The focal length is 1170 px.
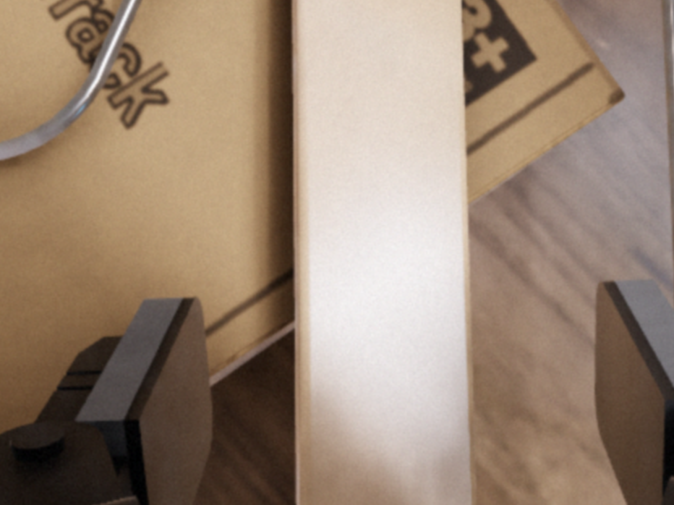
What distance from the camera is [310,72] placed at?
0.607 feet

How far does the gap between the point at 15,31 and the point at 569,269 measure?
0.440ft

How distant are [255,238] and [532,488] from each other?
0.338 feet

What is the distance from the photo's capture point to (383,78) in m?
0.186

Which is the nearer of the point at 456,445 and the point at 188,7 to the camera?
the point at 456,445

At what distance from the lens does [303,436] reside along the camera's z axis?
179 mm

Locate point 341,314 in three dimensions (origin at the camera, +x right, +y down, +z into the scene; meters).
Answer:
(0.001, 0.010, 0.181)

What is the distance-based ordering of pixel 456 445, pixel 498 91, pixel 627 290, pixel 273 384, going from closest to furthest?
1. pixel 627 290
2. pixel 456 445
3. pixel 498 91
4. pixel 273 384

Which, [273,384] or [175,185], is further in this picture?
[273,384]

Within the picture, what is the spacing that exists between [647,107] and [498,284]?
0.177ft

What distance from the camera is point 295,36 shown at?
187 millimetres

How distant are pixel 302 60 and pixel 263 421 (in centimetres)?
11.3

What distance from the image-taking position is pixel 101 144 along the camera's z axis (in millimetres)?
208

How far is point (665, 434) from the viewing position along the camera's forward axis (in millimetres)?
117

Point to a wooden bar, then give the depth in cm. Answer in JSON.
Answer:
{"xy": [365, 272], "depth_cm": 18.2}

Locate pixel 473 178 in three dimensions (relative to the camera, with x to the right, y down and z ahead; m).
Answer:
(0.024, -0.013, 0.206)

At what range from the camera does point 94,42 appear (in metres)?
0.208

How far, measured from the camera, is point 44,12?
0.208 metres
